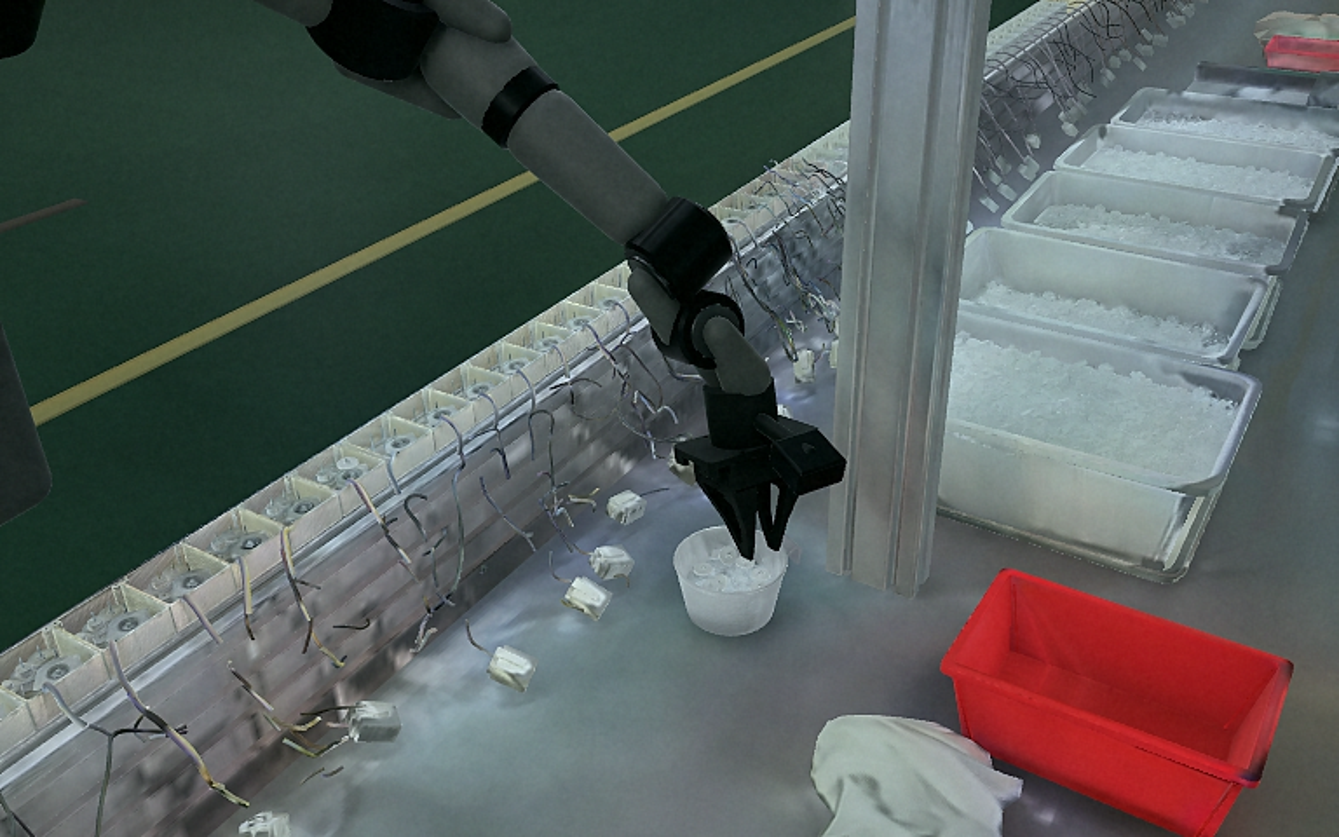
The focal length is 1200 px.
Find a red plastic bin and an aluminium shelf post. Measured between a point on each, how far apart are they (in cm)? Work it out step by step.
Red plastic bin: at (1196, 731), depth ≈ 87.3 cm
Aluminium shelf post: at (900, 436), depth ≈ 95.9 cm
Gap across the image ≈ 29.2 cm
Depth gap = 95.9 − 87.3 = 8.6 cm
Distance = √(gap across the image² + depth gap²) = √(29.2² + 8.6²) = 30.4 cm
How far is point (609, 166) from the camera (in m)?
0.874
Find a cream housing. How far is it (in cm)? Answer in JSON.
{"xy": [138, 611], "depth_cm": 76.9}
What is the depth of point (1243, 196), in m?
1.541
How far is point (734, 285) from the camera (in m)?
1.299
